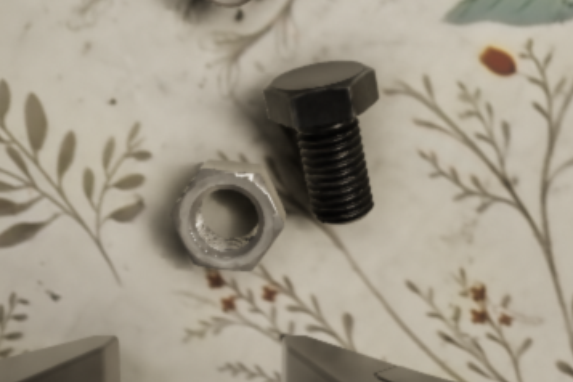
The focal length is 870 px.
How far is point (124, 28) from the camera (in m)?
0.206
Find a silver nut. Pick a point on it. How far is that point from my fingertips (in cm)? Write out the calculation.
Where the fingertips would meet: pixel (200, 357), depth ≈ 14.2 cm
Silver nut: pixel (244, 175), depth ≈ 19.6 cm
Ahead = object depth - fingertip depth = 19.6 - 14.2 = 5.4 cm
Right of the fingertips ≈ 0.7 cm
Down from the fingertips ≈ -2.5 cm
Total distance = √(ahead² + right² + down²) = √(5.4² + 0.7² + (-2.5)²) = 6.0 cm
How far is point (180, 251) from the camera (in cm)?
21.2
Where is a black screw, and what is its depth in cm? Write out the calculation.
Position in the image: (341, 178)
Edges: (321, 62), (321, 221)
Size in the image = 221 - 62 = 159 px
Real size ≈ 3.5 cm
Depth = focal length × real size / size in the image = 870 × 3.5 / 159 = 19.2 cm
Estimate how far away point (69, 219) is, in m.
0.214
